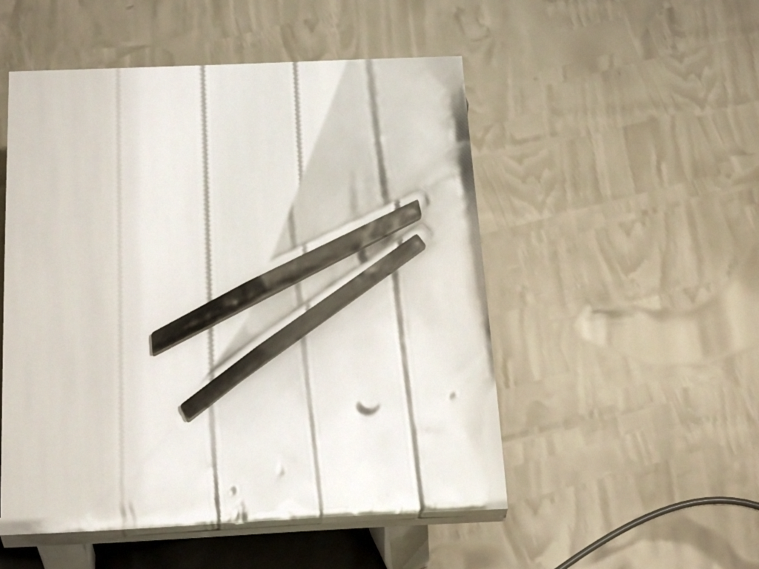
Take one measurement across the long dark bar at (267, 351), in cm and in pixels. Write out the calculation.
Actual size ≈ 29.4 cm
Edges: (182, 414), (421, 238)
Size in pixels = sqrt((421 - 182)^2 + (414 - 238)^2) = 297 px
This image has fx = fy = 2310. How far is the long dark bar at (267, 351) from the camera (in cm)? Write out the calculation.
Distance from the camera = focal length * actual size / size in pixels = 2310 * 29.4 / 297 = 228.7 cm
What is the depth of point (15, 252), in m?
2.241
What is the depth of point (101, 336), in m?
2.201
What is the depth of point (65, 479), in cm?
213.0
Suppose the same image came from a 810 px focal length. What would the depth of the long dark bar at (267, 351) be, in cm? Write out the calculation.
Distance from the camera = focal length * actual size / size in pixels = 810 * 29.4 / 297 = 80.2 cm
